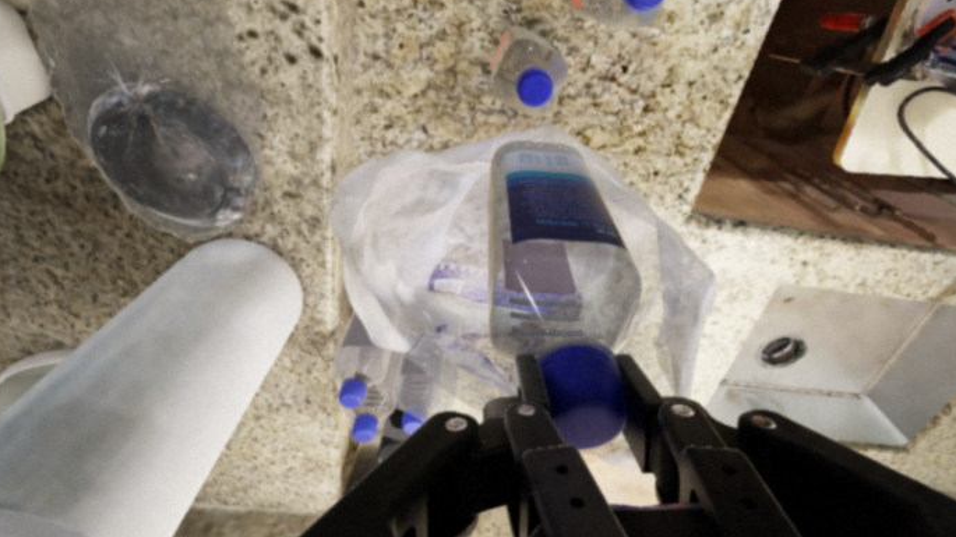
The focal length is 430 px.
### how far away is the empty water bottle seen at column 570, row 274 from the camera in this shot
In centimeters, please.
~16.4 centimeters

### Quick one: fingertip distance to the paper towel roll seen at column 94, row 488 (centimeters)?
~30.7 centimeters

### Work out how much the end effector should move sideways and vertically to point at the empty water bottle seen at column 570, row 274. In centimeters, please.
0.0 centimeters left, 3.9 centimeters up

